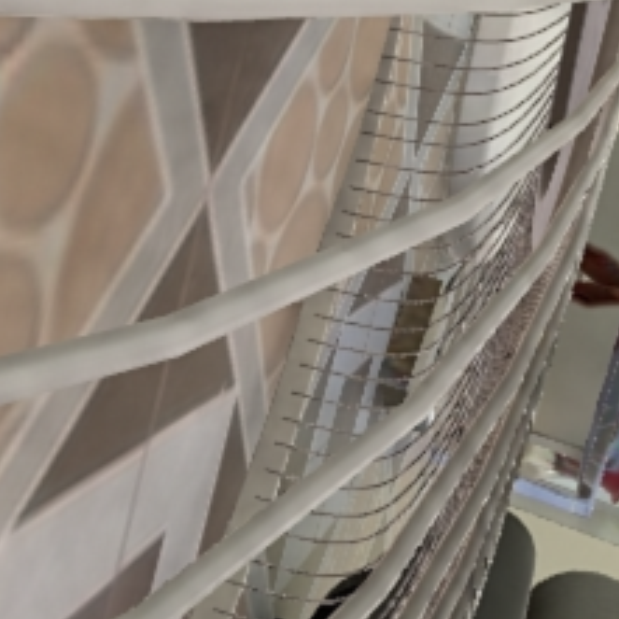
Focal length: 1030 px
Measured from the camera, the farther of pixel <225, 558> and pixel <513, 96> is pixel <513, 96>.
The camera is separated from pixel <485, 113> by 63.3 centimeters.
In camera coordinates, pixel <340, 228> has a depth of 41.9 centimeters.
